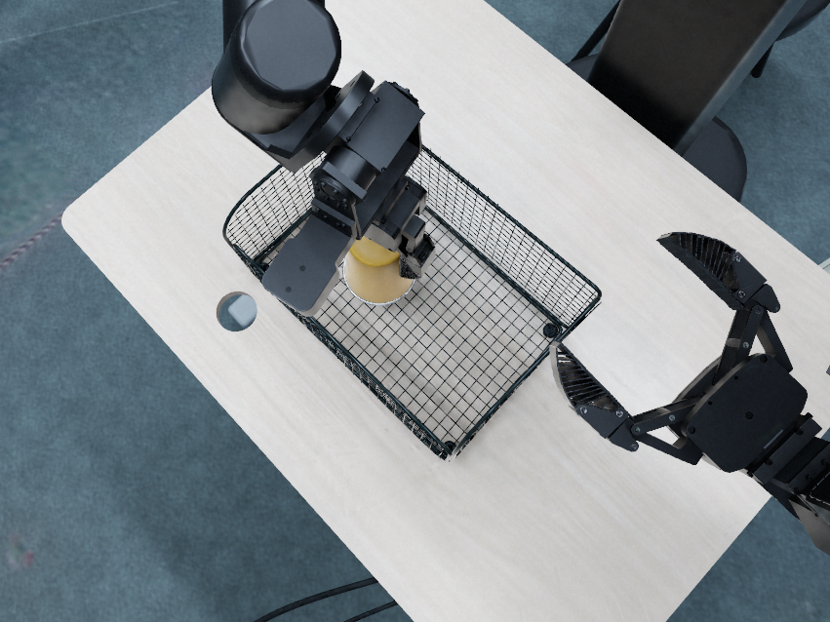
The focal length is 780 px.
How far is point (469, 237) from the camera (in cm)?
92.1
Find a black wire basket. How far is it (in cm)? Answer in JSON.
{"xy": [452, 448], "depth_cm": 85.3}
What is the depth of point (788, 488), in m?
0.513
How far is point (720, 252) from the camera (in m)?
0.558
